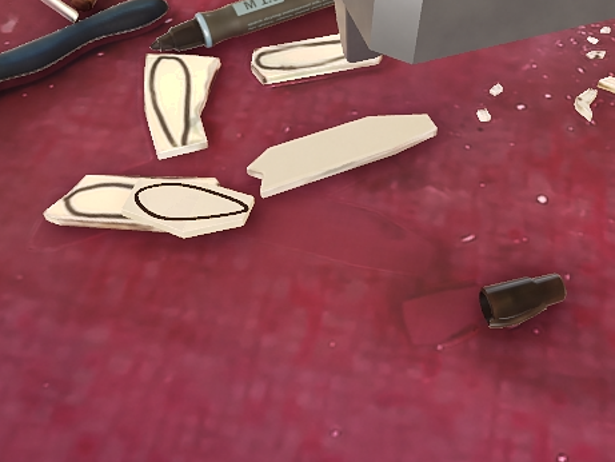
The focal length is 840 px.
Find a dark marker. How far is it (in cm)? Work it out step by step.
Pixel: (212, 34)
Edges: (237, 1), (246, 33)
Span in pixels = sqrt((246 - 237)^2 + (33 - 1)^2) = 33 px
Actual span: about 1.4 cm
Distance = focal length * actual span / span in pixels = 840 * 1.4 / 33 = 35.6 cm
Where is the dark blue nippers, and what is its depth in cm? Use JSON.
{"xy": [104, 23], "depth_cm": 36.6}
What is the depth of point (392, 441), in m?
0.265
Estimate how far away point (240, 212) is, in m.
0.309
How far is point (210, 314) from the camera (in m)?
0.292
